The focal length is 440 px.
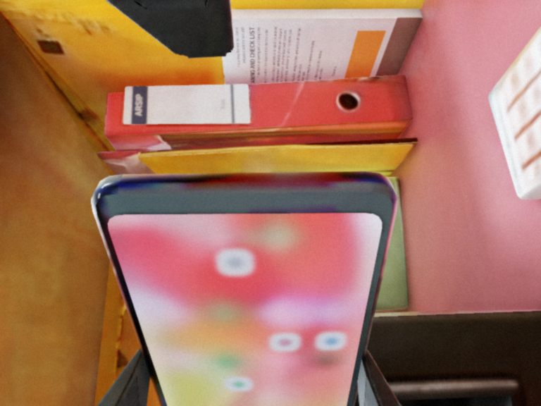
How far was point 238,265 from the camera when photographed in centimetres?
11.9

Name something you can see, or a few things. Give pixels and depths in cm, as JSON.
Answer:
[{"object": "red screen phone", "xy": [239, 301], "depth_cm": 12.7}]

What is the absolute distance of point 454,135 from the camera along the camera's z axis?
0.38 meters

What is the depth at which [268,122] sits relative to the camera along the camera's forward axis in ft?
1.58

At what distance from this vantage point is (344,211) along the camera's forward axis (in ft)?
0.36

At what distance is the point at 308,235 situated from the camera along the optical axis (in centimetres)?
11.3

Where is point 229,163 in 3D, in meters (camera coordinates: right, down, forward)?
(-0.046, -0.043, 0.489)

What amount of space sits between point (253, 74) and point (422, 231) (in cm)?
25.5

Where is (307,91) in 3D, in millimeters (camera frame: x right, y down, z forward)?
(41, -125, 494)

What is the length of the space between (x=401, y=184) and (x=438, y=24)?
0.586ft

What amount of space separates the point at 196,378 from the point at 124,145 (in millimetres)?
414

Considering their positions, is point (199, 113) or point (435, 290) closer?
point (435, 290)

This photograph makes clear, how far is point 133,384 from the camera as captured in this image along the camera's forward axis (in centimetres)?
13.6

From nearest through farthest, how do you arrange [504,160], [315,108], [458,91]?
[504,160]
[458,91]
[315,108]

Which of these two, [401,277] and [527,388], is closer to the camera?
[527,388]

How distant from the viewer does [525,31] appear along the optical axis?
27.6 cm

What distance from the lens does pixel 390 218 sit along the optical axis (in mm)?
110

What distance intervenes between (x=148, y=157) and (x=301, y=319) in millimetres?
364
